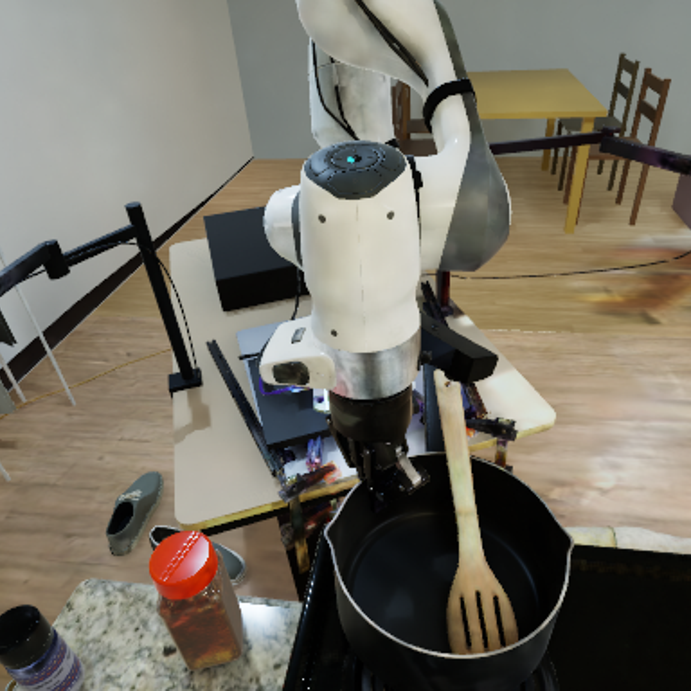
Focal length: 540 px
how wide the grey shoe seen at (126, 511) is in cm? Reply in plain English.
The span of the grey shoe seen at (126, 511) from edge to edge is 12.0cm.

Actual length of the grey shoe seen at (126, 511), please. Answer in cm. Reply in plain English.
In real life, the grey shoe seen at (126, 511) is about 29.1cm long.

